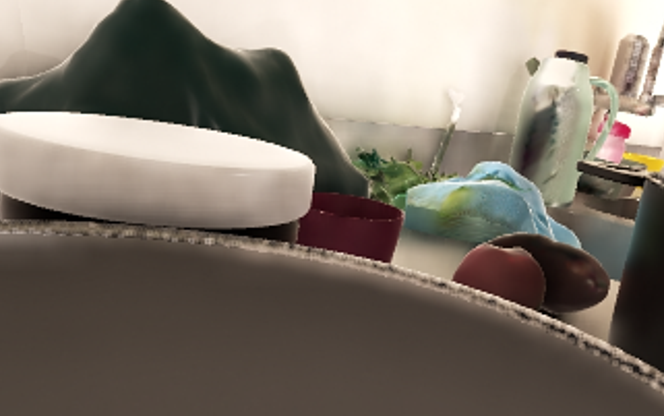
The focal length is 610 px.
**In terms of distance from the camera, by what margin does the tall green container seen at (x=565, y=102) exceed pixel (x=183, y=54)? Give it in centimeters.**
47.7

**Tell me the distance from the viewpoint to the chrome tap seen at (x=625, y=85). Give it in centimeters.**
120.7

**How far from the camera would you say pixel (x=557, y=348) is? Give it in centimeters.**
13.2

**From where the camera sits, does pixel (x=406, y=357) lie nearer than pixel (x=139, y=75)? Answer yes or no.**
yes

**How far away from the viewer does pixel (x=236, y=121) sit? Give it in centimeters.**
40.3

**Identify the one closer to the camera: pixel (x=323, y=263) or pixel (x=40, y=92).**
pixel (x=323, y=263)

